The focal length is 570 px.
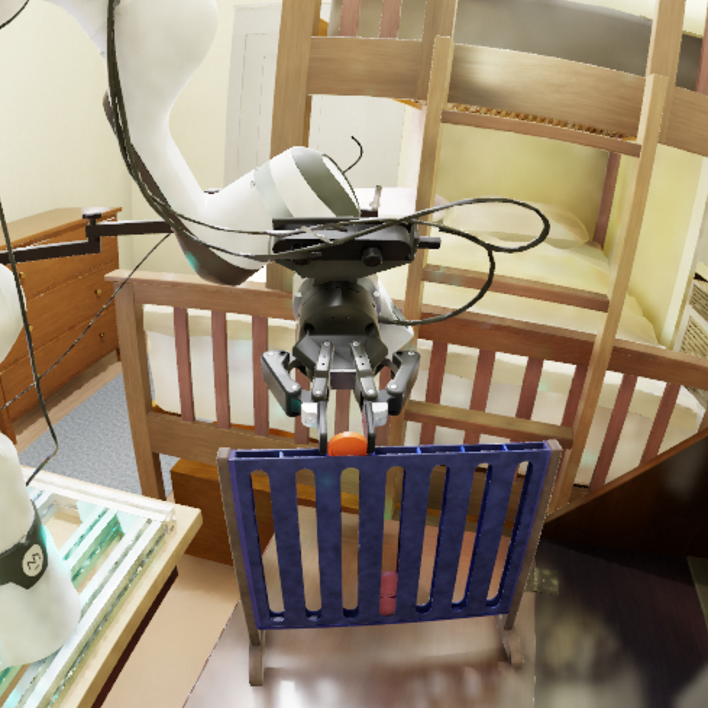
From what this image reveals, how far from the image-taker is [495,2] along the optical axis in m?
1.02

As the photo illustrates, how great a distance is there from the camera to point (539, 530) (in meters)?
0.46

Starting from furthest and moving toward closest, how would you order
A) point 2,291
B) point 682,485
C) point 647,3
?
point 647,3 → point 682,485 → point 2,291

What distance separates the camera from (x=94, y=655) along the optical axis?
1.786 ft

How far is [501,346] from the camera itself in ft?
3.75

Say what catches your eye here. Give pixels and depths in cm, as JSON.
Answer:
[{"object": "blue slatted panel", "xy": [517, 558], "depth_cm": 47.7}]

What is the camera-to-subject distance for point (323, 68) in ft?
3.37

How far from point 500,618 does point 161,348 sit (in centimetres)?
111.5

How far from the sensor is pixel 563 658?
19.65 inches

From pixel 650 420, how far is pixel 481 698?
2.970 feet

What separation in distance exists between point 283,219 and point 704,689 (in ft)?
2.08

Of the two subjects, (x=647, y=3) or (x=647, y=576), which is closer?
(x=647, y=576)

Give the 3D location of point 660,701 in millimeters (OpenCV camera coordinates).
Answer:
(308, 345, 435)

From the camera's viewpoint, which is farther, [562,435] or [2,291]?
[562,435]

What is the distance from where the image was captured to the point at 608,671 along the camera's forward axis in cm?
47.8

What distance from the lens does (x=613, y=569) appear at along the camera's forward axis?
0.62 meters

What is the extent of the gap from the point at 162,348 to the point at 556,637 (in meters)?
1.16

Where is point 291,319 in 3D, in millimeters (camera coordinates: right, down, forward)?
(-136, -77, 1237)
